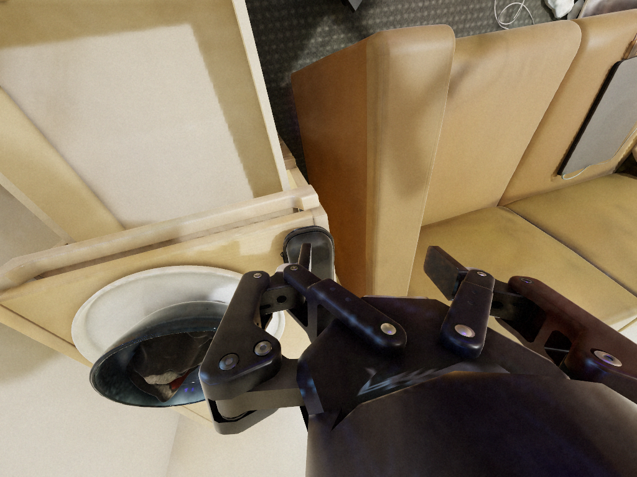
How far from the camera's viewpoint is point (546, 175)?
73.6 cm

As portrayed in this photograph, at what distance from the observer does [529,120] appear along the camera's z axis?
59.1cm

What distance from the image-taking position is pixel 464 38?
46.7 centimetres

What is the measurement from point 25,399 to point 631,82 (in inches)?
58.92

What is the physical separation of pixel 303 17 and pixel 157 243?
862mm

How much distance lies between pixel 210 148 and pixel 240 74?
0.400ft

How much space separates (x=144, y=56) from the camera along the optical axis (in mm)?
273

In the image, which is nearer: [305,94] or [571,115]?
[305,94]

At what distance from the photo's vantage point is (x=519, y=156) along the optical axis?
67.6 centimetres

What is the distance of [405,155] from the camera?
283 mm

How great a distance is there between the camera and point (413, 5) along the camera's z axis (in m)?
0.736

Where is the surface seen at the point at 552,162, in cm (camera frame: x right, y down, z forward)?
(79.7, -26.0, 70.5)

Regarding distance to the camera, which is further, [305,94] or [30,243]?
[305,94]

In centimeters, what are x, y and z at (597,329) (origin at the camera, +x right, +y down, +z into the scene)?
(10.0, 3.3, 7.4)

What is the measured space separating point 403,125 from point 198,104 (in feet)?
0.987

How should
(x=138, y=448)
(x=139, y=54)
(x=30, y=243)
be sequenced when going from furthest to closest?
(x=138, y=448)
(x=30, y=243)
(x=139, y=54)

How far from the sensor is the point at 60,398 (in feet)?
1.147
